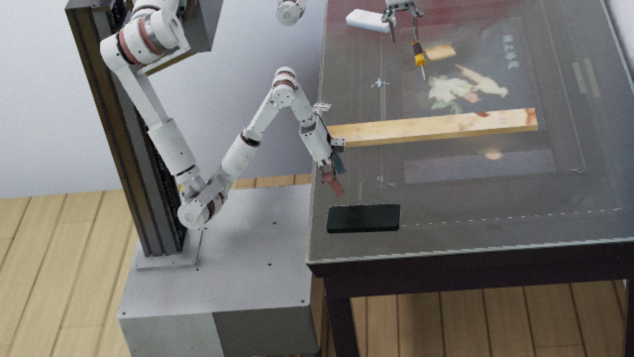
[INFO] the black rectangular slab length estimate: 17 centimeters
